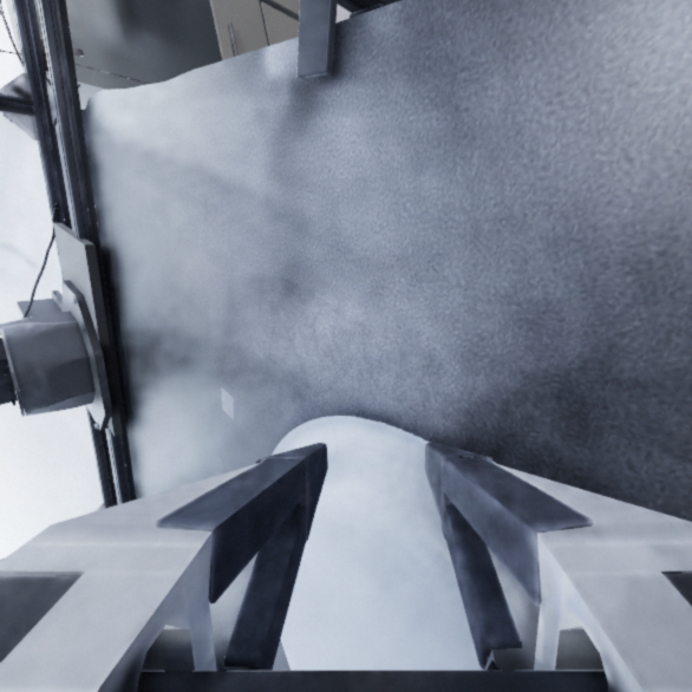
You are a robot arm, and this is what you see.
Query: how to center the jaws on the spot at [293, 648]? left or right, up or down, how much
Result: Left 5.0 centimetres, down 16.6 centimetres.
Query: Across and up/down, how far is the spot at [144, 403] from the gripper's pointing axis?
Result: Left 28.8 centimetres, down 10.9 centimetres.
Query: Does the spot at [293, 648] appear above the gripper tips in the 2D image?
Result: No.
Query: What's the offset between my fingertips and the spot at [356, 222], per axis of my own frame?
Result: Left 0.8 centimetres, up 8.1 centimetres, forward 3.9 centimetres.
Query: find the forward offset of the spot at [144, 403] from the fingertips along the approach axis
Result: Approximately 30.1 centimetres.
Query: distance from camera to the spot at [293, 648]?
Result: Approximately 21.7 centimetres.
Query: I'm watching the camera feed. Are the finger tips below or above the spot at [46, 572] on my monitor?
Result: Above.
